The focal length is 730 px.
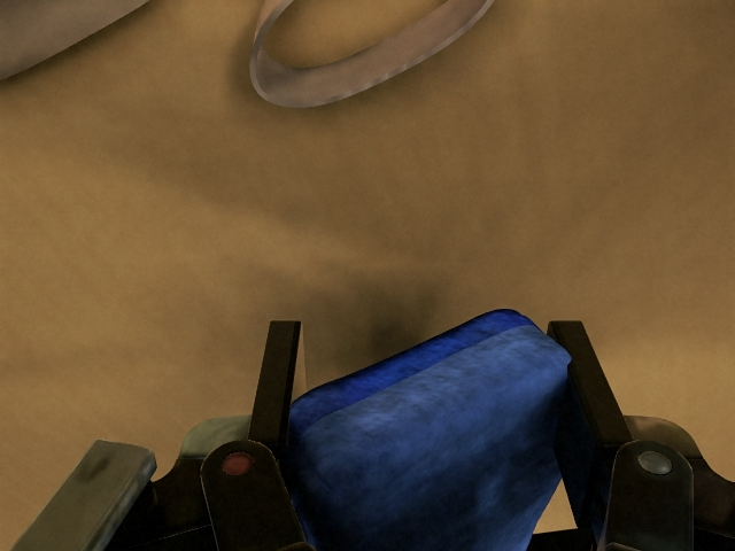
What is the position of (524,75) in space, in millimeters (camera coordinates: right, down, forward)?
(33, -42, 154)

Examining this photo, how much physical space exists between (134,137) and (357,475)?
0.308 feet

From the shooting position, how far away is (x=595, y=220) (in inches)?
7.32

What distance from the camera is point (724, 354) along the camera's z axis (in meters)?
0.229

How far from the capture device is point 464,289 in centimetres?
20.6

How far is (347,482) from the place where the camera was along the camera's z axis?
0.120 meters

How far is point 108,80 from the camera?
0.507ft

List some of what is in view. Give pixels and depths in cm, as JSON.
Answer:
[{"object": "rubber band", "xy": [353, 75], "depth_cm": 14.4}]

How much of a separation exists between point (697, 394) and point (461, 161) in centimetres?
13.5

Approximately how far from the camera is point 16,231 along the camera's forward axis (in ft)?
0.615

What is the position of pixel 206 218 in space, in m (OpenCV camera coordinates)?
(-0.041, -0.014, 0.185)

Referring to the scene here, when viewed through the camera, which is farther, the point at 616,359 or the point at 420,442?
the point at 616,359

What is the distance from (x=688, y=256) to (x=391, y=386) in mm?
106

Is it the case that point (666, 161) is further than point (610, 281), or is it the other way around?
point (610, 281)

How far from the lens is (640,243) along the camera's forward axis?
0.631 ft

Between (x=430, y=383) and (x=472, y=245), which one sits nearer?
(x=430, y=383)

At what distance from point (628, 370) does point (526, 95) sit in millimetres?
116

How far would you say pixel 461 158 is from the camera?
171mm
